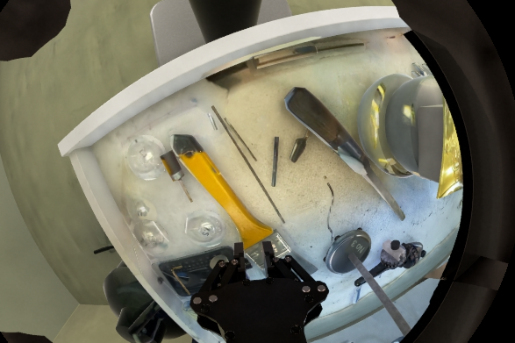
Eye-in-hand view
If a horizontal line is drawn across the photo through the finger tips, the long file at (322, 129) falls above it.
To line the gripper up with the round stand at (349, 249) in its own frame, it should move 5.3 in right and 1.7 in down.
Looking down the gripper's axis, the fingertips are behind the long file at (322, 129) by 1.1 in.
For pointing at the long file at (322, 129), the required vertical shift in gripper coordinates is up.
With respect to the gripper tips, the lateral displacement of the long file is 2.6 in right.
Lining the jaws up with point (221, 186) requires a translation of 1.2 in left and 1.8 in up.
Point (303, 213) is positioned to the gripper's right.
